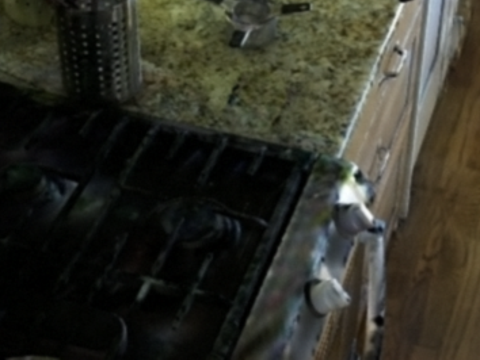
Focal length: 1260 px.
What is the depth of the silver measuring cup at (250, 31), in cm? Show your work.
True span ≈ 7.8 cm
Opposite edges: (226, 28), (275, 35)
Span in the image = √((275 − 226)² + (35 − 28)²) = 49 px
Distance = focal length × true span ÷ span in the image = 1260 × 7.8 ÷ 49 = 200.6 cm
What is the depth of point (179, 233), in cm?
166.9
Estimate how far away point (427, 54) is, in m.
2.958
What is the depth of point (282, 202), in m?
1.690
